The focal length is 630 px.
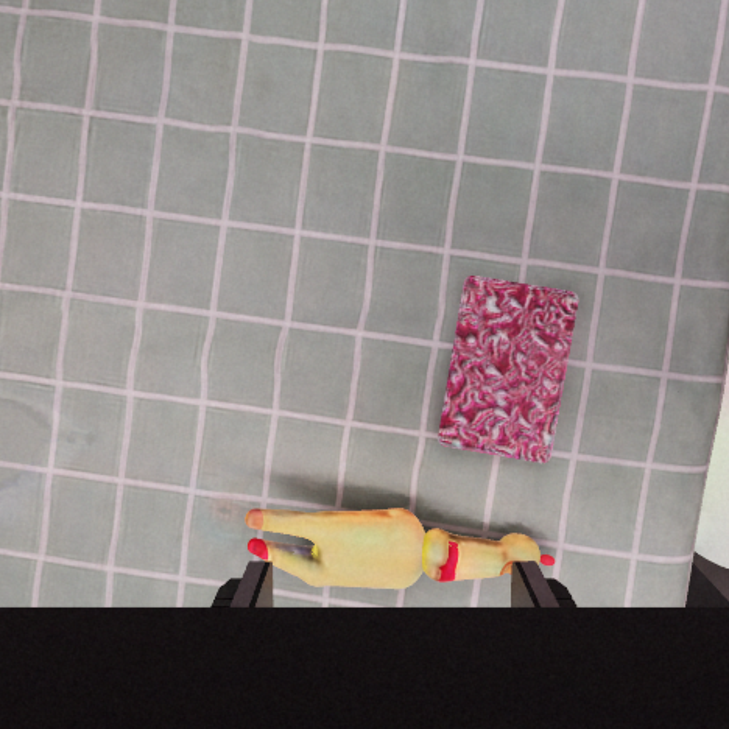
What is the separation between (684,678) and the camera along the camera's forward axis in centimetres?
4.3

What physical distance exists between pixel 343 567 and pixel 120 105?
25.3 centimetres

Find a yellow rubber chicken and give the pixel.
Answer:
(387, 558)

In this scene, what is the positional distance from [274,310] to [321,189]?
66 mm

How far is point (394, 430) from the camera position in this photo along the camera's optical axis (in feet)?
1.075

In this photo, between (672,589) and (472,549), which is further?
(672,589)

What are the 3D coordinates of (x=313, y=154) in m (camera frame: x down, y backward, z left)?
(-0.106, -0.306, 0.026)

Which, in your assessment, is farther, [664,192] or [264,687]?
[664,192]

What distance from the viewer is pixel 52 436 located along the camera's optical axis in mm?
341

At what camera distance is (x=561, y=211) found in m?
0.300

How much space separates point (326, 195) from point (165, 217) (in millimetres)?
83

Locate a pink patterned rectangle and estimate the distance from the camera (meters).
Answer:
(516,338), 0.310 meters

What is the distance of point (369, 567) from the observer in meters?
0.309

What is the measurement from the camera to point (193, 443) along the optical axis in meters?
0.337

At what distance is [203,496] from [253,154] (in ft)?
0.587

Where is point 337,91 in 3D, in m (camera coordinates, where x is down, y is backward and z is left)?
(-0.137, -0.300, 0.014)

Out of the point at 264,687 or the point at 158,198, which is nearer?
the point at 264,687

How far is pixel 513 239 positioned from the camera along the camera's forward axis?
305 mm

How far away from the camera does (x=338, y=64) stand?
0.975 ft
